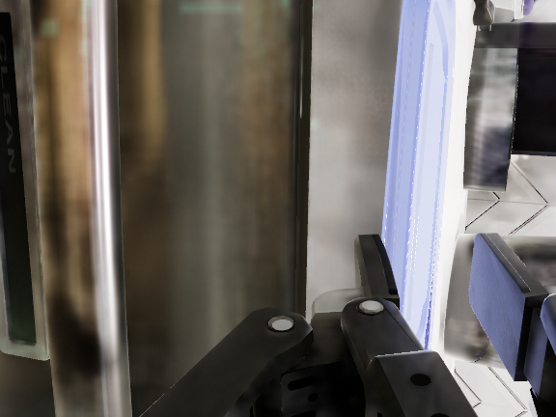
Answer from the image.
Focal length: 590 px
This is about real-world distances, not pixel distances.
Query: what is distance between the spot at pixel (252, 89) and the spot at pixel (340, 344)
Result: Roughly 5.4 inches.
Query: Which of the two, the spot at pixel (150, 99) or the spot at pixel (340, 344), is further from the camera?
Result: The spot at pixel (150, 99).
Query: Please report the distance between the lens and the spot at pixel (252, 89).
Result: Roughly 9.0 inches.
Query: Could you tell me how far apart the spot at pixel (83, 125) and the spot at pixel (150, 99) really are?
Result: Roughly 2.1 inches.
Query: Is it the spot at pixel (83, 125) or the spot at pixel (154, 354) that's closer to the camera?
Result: The spot at pixel (83, 125).
